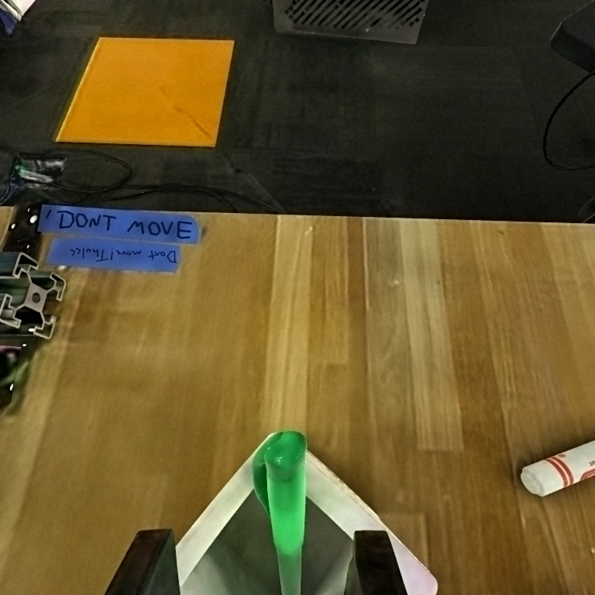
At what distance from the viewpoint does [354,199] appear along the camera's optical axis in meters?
1.186

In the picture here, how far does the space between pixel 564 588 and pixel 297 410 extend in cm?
16.5

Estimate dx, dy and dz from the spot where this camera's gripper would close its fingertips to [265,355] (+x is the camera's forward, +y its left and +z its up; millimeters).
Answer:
(147, 13, 21)

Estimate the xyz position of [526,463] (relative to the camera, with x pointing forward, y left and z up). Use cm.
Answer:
(19.9, -13.4, -9.7)

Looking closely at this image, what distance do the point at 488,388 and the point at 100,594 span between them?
0.247 m

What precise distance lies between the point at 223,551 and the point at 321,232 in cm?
20.3

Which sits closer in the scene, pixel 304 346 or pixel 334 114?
pixel 304 346

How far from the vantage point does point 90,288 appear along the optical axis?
242 millimetres

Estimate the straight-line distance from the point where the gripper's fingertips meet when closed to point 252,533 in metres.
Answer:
0.123

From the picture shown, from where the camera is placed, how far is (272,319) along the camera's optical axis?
0.762ft

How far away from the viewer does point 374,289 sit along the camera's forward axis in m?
0.240

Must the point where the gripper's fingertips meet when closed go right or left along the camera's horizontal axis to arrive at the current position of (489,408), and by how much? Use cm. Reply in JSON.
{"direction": "right", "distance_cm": 12.7}

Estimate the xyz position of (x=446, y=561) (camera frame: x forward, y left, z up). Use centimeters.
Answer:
(18.2, -8.0, -14.1)

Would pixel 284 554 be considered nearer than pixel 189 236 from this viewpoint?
Yes

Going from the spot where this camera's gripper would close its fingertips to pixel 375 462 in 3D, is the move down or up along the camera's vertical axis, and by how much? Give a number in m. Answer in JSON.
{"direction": "down", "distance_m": 0.038}

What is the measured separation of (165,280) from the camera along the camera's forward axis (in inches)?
9.59

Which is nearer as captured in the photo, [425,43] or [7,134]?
[7,134]

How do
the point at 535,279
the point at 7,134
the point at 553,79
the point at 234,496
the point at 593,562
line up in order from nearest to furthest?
the point at 234,496 → the point at 593,562 → the point at 535,279 → the point at 7,134 → the point at 553,79

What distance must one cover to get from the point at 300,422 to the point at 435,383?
0.293 feet

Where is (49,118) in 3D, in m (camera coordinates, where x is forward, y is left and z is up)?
(1.336, 0.976, 0.705)

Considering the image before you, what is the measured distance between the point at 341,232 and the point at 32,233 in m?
0.235

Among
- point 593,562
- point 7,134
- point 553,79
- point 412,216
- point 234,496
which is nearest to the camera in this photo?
point 234,496

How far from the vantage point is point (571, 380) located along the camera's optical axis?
21.6 cm

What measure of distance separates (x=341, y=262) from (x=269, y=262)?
0.052m

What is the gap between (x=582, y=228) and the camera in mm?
258

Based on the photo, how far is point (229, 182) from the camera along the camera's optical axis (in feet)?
3.989

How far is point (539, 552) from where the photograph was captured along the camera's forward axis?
183mm
